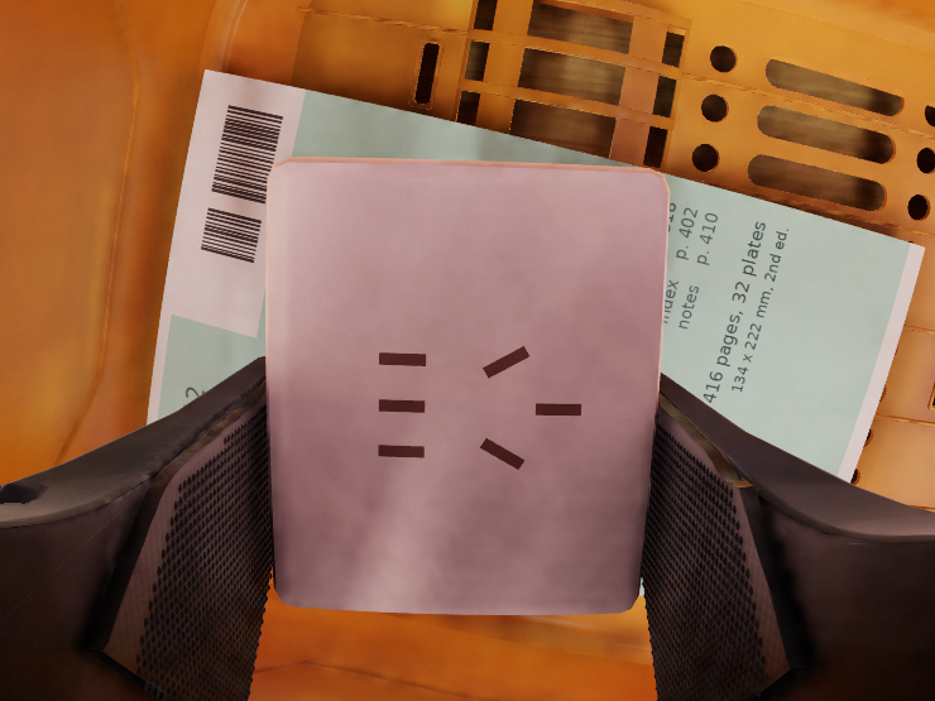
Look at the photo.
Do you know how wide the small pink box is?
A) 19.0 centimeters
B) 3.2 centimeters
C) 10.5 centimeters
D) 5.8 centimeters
D) 5.8 centimeters

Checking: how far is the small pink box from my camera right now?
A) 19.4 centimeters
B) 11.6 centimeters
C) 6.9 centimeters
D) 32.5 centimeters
B) 11.6 centimeters

